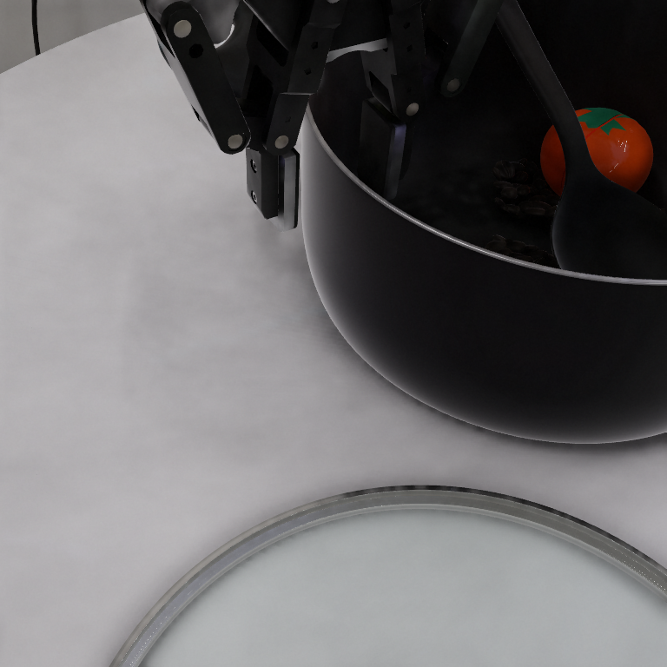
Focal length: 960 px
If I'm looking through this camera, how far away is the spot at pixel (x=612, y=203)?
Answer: The distance between the lens and the spot at pixel (x=612, y=203) is 47.4 cm.
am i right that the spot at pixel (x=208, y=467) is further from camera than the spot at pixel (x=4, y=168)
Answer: no
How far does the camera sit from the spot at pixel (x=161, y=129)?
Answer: Measured from the camera, the spot at pixel (x=161, y=129) is 56.5 cm away.
